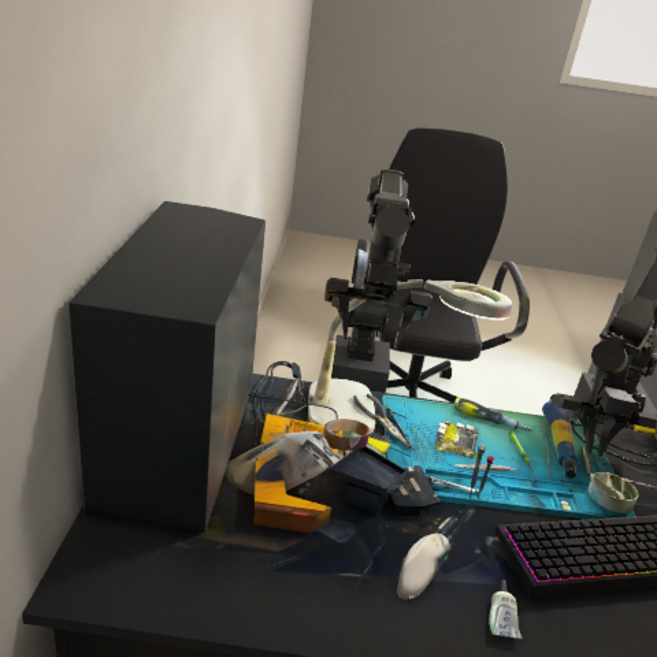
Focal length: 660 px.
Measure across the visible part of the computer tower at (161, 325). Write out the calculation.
Actual span ≈ 54.6 cm
Endpoints: (144, 522), (172, 202)
Span in pixels = √((172 - 144)² + (522 - 202)²) = 321 px
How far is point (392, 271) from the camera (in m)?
1.09
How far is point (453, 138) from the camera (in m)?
2.32
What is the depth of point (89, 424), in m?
0.95
